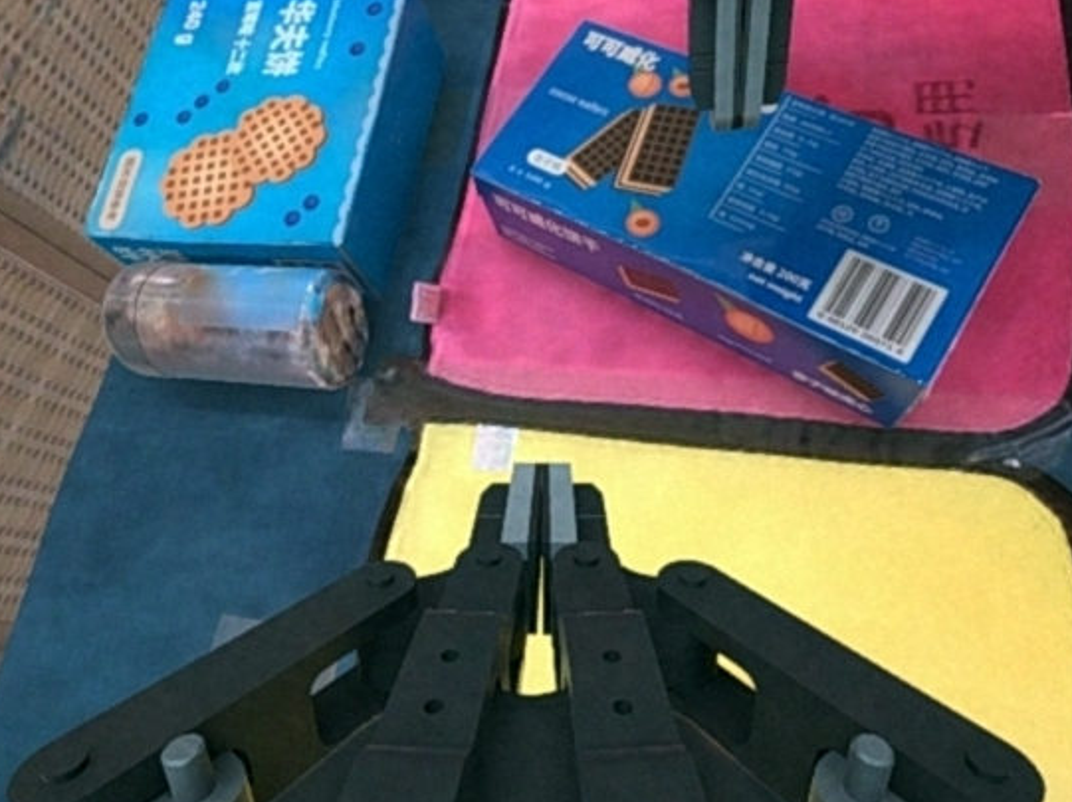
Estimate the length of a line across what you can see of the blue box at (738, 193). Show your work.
Physical size ~ 21.3 cm
Opposite edges: (529, 89), (972, 309)
Apparent size = sqrt((972 - 529)**2 + (309 - 89)**2) = 495 px
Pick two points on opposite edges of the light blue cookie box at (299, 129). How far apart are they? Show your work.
Physical size ~ 15.9 cm
Opposite edges: (135, 87), (419, 160)
Apparent size = sqrt((419 - 135)**2 + (160 - 87)**2) = 293 px
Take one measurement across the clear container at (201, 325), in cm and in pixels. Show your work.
Physical size ~ 5.5 cm
Opposite edges: (247, 382), (256, 265)
Apparent size = sqrt((256 - 247)**2 + (382 - 265)**2) = 117 px
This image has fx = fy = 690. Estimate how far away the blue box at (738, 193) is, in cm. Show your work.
Distance from the camera = focal length * physical size / apparent size = 690 * 21.3 / 495 = 29.7 cm
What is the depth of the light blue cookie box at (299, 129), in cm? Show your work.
Distance from the camera = focal length * physical size / apparent size = 690 * 15.9 / 293 = 37.4 cm
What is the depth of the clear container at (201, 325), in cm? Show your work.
Distance from the camera = focal length * physical size / apparent size = 690 * 5.5 / 117 = 32.4 cm
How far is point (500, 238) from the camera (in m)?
0.364
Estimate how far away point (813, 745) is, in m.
0.097
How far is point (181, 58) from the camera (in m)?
0.380
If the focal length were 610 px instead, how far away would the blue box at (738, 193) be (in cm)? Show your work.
Distance from the camera = focal length * physical size / apparent size = 610 * 21.3 / 495 = 26.2 cm
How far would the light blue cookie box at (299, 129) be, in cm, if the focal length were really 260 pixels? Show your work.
Distance from the camera = focal length * physical size / apparent size = 260 * 15.9 / 293 = 14.1 cm
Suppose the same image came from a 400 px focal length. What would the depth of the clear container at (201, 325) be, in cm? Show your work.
Distance from the camera = focal length * physical size / apparent size = 400 * 5.5 / 117 = 18.8 cm
